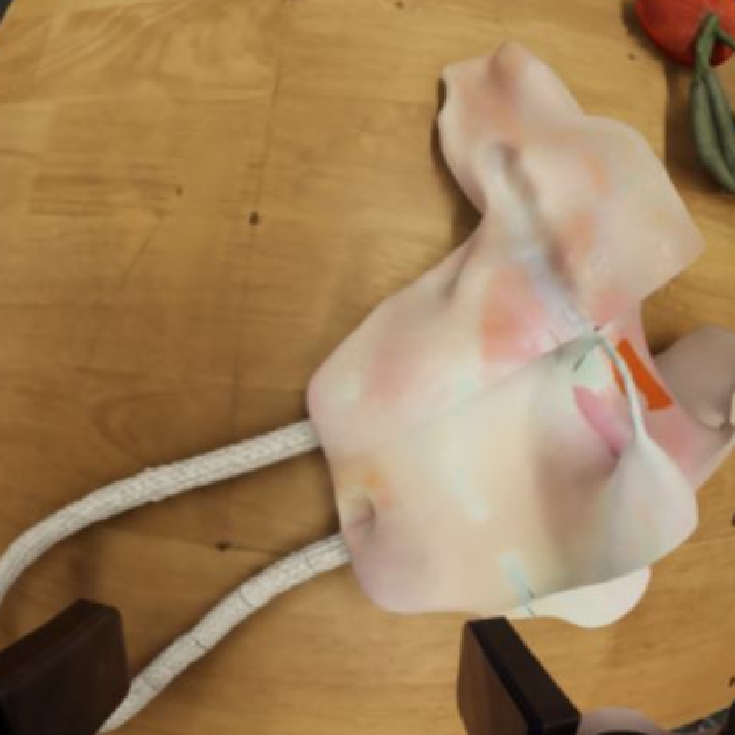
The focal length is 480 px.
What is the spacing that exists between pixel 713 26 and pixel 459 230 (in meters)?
0.227

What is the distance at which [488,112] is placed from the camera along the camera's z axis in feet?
0.616

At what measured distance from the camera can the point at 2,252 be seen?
201mm

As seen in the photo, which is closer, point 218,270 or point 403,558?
point 403,558

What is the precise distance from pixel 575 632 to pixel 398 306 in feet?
0.639

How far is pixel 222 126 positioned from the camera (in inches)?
8.44

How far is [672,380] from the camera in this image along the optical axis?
0.184 metres

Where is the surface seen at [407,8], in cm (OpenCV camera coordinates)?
(2.7, -21.0, 22.7)

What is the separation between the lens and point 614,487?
12.3 centimetres

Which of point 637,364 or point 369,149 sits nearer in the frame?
point 637,364

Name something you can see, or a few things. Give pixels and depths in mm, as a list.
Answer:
- white rope (0, 582): 161 mm
- red plush toy (695, 34): 203 mm

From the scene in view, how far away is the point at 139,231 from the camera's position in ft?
0.683

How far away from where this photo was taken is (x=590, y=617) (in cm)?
17.7

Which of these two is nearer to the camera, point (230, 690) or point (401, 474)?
point (401, 474)

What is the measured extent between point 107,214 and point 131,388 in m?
0.089

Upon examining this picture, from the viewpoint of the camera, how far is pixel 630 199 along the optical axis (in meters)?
0.148

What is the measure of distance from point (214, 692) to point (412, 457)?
164 millimetres

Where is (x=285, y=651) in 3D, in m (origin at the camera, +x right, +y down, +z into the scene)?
(-0.037, 0.138, 0.202)
